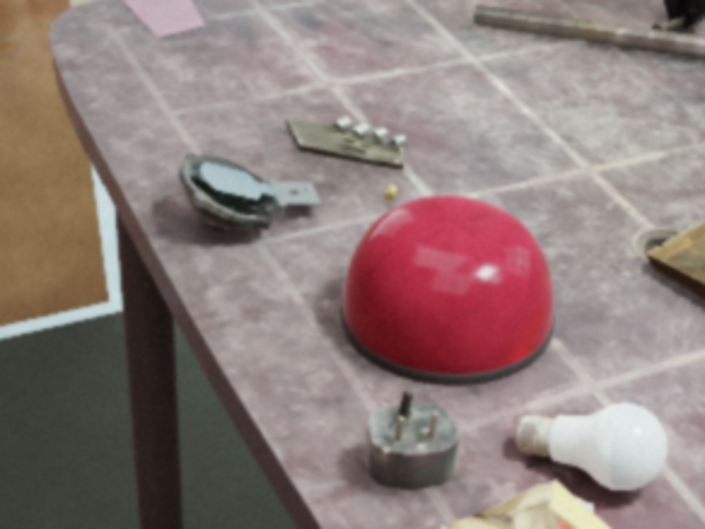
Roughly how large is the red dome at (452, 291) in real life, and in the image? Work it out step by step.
Real span ≈ 15.1 cm
Opposite edges: (342, 291), (552, 291)
Apparent span = 552 - 342 = 210 px
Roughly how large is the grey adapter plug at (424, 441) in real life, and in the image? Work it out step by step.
Real span ≈ 5.8 cm
Opposite edges: (367, 436), (458, 444)
Apparent span = sqrt((458 - 367)^2 + (444 - 436)^2) = 91 px
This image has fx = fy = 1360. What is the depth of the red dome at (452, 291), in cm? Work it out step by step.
Depth = focal length * real span / apparent span = 1360 * 15.1 / 210 = 97.8 cm
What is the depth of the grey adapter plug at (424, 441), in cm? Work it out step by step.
Depth = focal length * real span / apparent span = 1360 * 5.8 / 91 = 86.7 cm
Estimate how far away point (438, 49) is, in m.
1.35
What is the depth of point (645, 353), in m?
1.01
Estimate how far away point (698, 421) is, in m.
0.96
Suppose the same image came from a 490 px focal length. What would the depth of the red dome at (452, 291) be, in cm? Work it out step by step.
Depth = focal length * real span / apparent span = 490 * 15.1 / 210 = 35.2 cm
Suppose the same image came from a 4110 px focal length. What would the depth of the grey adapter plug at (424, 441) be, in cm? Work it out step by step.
Depth = focal length * real span / apparent span = 4110 * 5.8 / 91 = 262.0 cm
